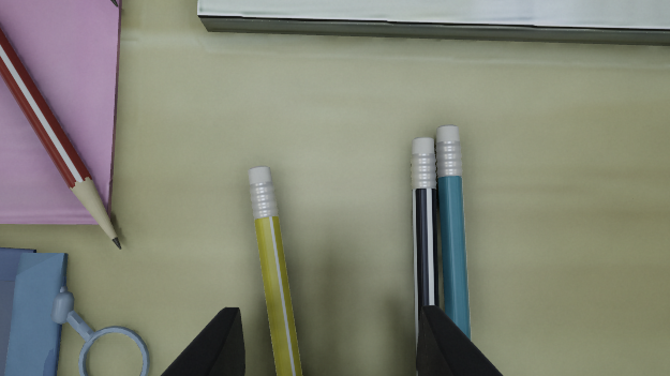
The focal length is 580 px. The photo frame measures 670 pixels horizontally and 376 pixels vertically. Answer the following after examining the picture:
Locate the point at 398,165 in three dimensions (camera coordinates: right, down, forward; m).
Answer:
(0.019, -0.007, 0.175)

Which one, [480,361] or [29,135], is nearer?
[480,361]

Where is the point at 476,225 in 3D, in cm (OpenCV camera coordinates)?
(4.2, 1.1, 17.3)

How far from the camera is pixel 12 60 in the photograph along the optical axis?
170mm

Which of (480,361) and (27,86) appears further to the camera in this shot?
(27,86)

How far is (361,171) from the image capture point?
17.5cm

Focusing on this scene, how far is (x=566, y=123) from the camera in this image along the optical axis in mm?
176

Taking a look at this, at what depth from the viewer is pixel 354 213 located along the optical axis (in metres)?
0.174

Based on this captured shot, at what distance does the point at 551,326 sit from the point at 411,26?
97 mm

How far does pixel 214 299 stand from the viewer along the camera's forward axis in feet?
0.565

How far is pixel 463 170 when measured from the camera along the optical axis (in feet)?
0.574

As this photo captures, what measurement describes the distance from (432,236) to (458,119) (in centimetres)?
3.7

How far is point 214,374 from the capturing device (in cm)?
8.4

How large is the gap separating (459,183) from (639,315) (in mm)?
66

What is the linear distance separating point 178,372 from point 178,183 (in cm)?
10.3

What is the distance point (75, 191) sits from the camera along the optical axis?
16.6 cm
